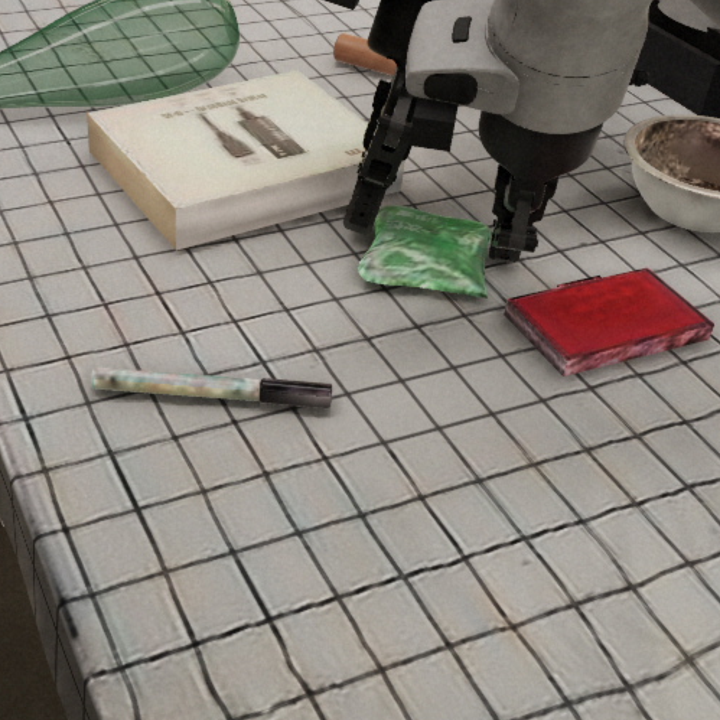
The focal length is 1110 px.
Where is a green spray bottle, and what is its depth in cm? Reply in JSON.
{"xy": [127, 68], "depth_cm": 93.6}
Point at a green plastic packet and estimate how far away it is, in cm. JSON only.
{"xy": [437, 266], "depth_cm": 78.9}
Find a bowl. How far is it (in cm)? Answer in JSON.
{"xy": [688, 208], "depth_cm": 83.1}
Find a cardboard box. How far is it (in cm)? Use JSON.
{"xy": [316, 192], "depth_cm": 85.0}
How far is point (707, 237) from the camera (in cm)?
86.1
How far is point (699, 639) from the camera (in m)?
0.560
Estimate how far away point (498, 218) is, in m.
0.765
